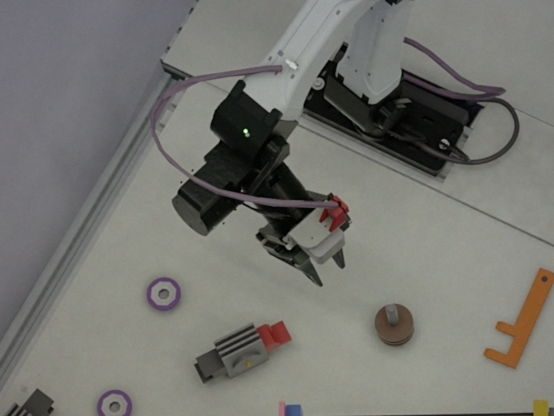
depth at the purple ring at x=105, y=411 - 10.0 feet
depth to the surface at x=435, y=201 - 10.2 feet
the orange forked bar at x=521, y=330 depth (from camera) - 10.0 feet
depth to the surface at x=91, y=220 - 10.5 feet
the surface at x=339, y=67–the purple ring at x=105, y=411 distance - 1.6 feet
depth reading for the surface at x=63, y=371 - 10.1 feet
